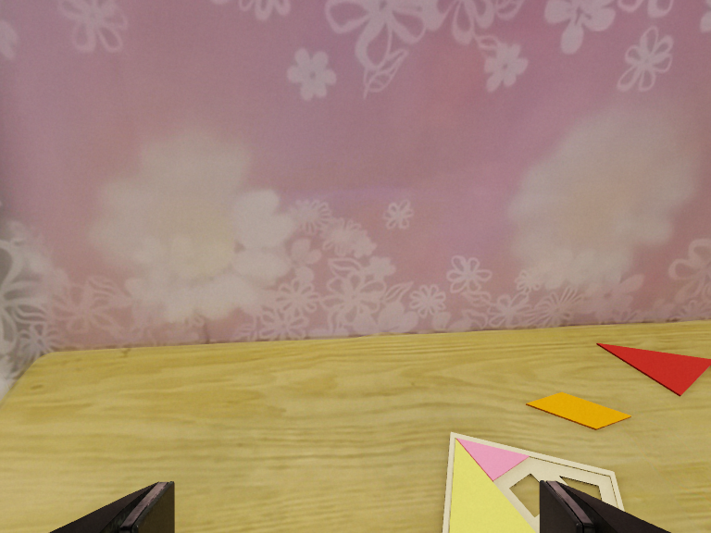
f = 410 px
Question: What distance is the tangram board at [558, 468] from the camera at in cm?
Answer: About 33.7 cm

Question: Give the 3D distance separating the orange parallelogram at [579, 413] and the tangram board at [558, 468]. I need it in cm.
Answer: About 6.8 cm

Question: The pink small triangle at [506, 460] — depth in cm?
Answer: About 33.9 cm

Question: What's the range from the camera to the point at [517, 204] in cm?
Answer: About 41.6 cm

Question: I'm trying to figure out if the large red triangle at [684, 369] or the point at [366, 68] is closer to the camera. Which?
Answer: The point at [366, 68]

